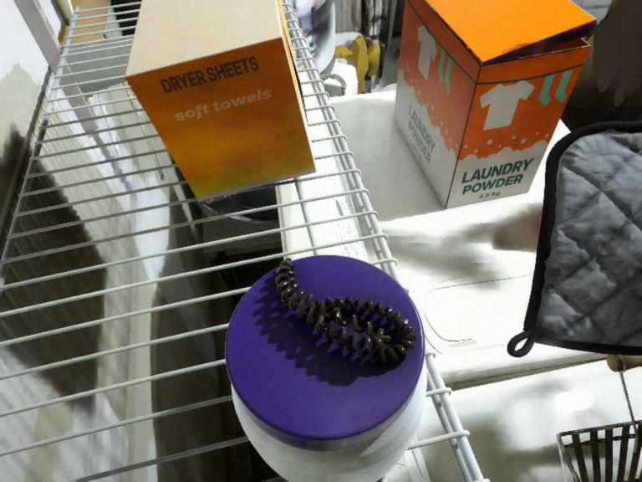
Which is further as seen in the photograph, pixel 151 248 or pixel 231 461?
pixel 231 461

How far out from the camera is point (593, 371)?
0.590 metres

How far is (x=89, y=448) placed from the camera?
1.592 feet

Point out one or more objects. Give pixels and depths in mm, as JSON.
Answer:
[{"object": "slatted basket", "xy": [630, 363], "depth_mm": 451}, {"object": "orange detergent box", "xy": [452, 82], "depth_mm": 654}]

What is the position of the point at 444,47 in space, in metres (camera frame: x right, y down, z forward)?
(0.182, -0.286, 0.658)

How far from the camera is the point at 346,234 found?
0.634 meters

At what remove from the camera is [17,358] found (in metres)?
0.390

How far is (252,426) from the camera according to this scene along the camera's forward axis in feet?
0.665

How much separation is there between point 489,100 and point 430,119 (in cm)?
15.2

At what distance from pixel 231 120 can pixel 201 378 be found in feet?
3.107

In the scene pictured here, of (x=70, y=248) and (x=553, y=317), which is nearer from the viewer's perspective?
(x=553, y=317)

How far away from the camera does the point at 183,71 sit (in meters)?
0.284

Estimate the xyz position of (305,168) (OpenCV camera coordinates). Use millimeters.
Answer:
(-13, -60, 367)

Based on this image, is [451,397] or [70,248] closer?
[70,248]

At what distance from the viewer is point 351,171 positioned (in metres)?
0.394

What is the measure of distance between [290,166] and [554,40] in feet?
1.408

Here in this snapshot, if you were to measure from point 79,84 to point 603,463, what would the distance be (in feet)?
2.448

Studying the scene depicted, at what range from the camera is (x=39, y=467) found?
39.0 centimetres
